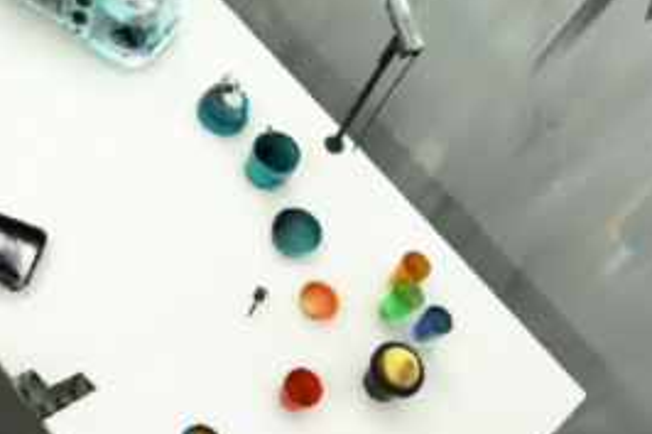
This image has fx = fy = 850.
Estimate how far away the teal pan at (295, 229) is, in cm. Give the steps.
Physical span ≈ 10.9 cm
Edges: (270, 232), (320, 232)
Span in pixels = 320 - 270 = 50 px
Depth = focal length × physical span / span in pixels = 850 × 10.9 / 50 = 185.3 cm
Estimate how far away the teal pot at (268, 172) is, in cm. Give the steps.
Physical span ≈ 12.9 cm
Edges: (257, 185), (286, 134)
Span in pixels = √((286 - 257)² + (185 - 134)²) = 59 px
Depth = focal length × physical span / span in pixels = 850 × 12.9 / 59 = 185.8 cm
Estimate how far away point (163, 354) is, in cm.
159.4
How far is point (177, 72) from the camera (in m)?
1.943
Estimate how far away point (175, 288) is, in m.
1.669
